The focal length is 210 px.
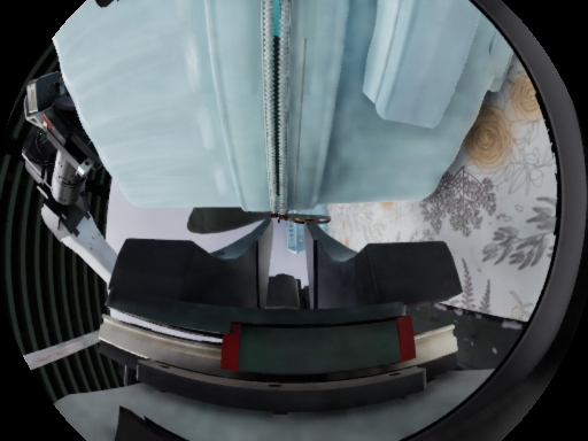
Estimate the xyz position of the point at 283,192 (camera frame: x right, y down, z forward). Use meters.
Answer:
(-0.006, -0.015, 0.108)

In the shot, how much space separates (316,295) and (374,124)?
0.090 metres

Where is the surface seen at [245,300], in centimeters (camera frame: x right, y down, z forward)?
(-1.9, 3.2, 7.8)

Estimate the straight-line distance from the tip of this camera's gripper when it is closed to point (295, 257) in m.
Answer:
0.602

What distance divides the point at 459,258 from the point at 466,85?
0.371ft

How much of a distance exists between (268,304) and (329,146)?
318 mm

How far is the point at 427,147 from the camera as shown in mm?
92

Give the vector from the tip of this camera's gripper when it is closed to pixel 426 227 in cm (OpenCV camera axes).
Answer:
(11.8, 0.9, 1.1)

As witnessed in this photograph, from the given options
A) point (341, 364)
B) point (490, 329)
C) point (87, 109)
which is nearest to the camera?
point (341, 364)

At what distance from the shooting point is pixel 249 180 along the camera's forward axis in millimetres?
101

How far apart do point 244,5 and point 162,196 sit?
0.111 meters

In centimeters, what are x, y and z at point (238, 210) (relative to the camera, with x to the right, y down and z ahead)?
(-13.9, -2.4, 50.8)

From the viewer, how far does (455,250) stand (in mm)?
120

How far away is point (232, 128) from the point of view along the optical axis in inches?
2.98

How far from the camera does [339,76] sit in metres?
0.062

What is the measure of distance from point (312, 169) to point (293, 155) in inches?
0.51

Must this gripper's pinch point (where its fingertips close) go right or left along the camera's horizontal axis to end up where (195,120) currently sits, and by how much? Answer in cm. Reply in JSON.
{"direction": "left", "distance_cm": 3.9}

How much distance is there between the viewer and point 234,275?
0.212 ft

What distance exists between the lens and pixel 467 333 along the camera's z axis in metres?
0.095

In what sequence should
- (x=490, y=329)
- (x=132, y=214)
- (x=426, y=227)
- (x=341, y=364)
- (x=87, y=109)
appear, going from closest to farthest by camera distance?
(x=341, y=364), (x=87, y=109), (x=490, y=329), (x=426, y=227), (x=132, y=214)

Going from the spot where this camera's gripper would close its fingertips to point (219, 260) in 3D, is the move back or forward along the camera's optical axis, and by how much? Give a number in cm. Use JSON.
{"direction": "back", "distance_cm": 9.4}

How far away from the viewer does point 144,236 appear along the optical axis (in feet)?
2.300

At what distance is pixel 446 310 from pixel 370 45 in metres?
0.177

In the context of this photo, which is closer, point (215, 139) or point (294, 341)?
point (294, 341)

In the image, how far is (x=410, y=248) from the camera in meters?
0.037

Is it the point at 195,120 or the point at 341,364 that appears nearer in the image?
the point at 341,364

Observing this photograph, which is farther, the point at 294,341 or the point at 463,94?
the point at 463,94
